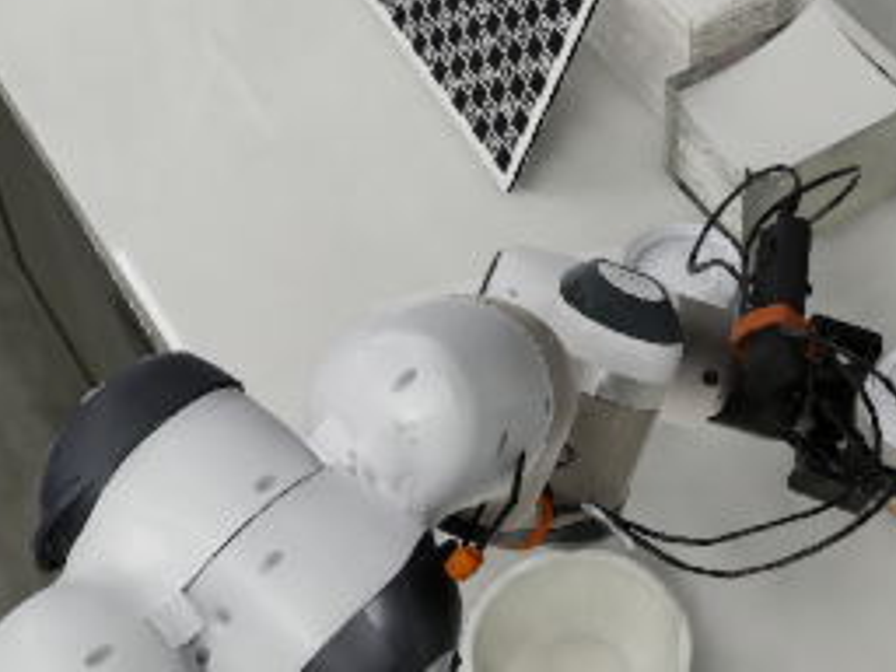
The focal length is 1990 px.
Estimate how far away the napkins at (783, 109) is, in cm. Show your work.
Physical size ≈ 14.6 cm
Edge pixels: (724, 153), (860, 53)
Size in pixels = √((860 − 724)² + (153 − 53)²) = 169 px
Depth = focal length × physical size ÷ size in pixels = 1990 × 14.6 ÷ 169 = 171.9 cm
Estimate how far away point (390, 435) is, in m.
0.944
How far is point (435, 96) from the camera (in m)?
1.777
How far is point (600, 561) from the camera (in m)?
1.391
